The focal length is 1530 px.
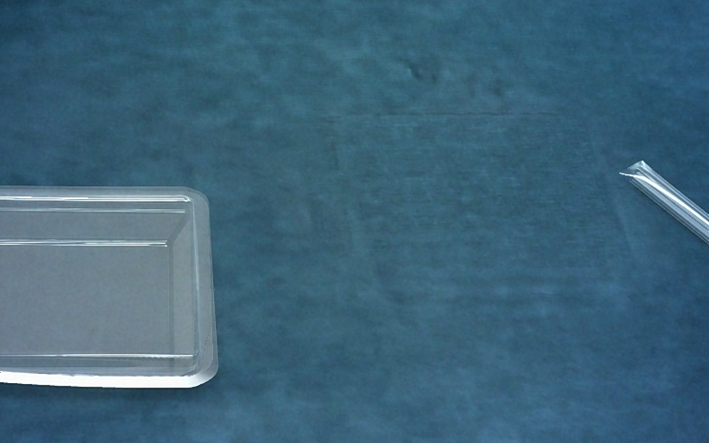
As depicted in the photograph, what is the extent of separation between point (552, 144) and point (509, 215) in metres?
0.073

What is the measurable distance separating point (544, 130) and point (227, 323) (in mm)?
256

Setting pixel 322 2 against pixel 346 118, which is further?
pixel 322 2

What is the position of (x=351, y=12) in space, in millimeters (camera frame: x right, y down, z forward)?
(-2, -139, 1011)

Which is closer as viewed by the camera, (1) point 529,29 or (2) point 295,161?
(2) point 295,161

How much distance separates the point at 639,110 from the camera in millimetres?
971

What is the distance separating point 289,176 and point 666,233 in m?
0.223

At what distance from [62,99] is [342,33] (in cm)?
19.1

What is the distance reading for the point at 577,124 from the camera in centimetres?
95.5

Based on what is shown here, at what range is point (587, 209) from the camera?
90.1 cm

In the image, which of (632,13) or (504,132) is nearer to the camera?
(504,132)

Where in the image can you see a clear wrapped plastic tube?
[691, 212]

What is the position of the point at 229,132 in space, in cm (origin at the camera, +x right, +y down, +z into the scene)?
(-7.5, -5.3, 91.5)

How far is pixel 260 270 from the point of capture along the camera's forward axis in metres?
0.837

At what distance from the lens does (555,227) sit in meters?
0.887

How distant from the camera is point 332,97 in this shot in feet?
3.110

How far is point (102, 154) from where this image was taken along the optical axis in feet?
2.918

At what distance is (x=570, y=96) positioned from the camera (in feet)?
3.194
